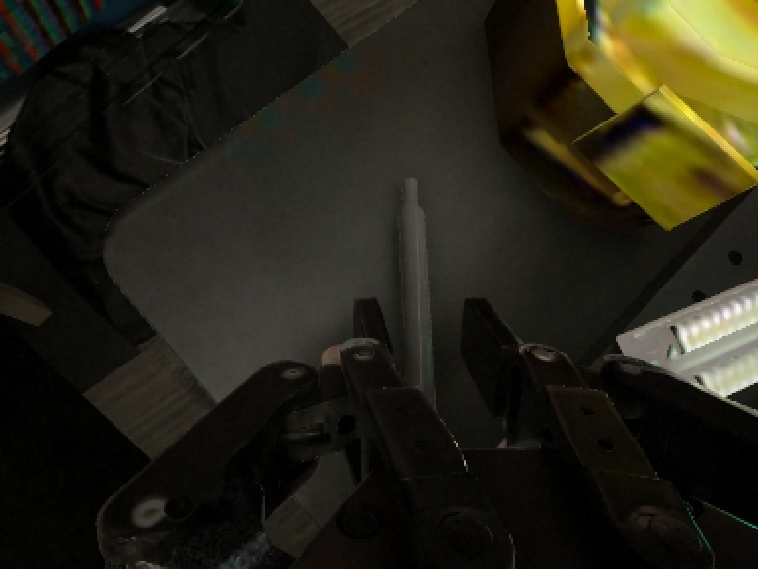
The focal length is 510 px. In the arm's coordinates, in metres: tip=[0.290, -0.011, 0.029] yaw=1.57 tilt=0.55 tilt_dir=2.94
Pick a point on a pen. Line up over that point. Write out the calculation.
Pen: pixel (421, 311)
Going straight down, the gripper lands at: (412, 330)
Gap right in the image ≈ 0.003 m
Gap up in the image ≈ 0.007 m
Image right, in the arm's axes = (cos(yaw), sin(yaw)) = (cos(1.57), sin(1.57)) = (0.001, 1.000)
Image up, in the arm's axes = (-sin(yaw), cos(yaw)) = (-1.000, 0.001)
Move = gap right × image right + gap up × image up = 0.003 × (0.001, 1.000) + 0.007 × (-1.000, 0.001) = (-0.007, 0.003) m
New position = tip + move = (0.290, -0.011) + (-0.007, 0.003) = (0.283, -0.008) m
Length of the move = √((-0.007)² + 0.003²) = 0.008 m
Lined up before the move (within 0.02 m)? 0.008 < 0.02, so yes
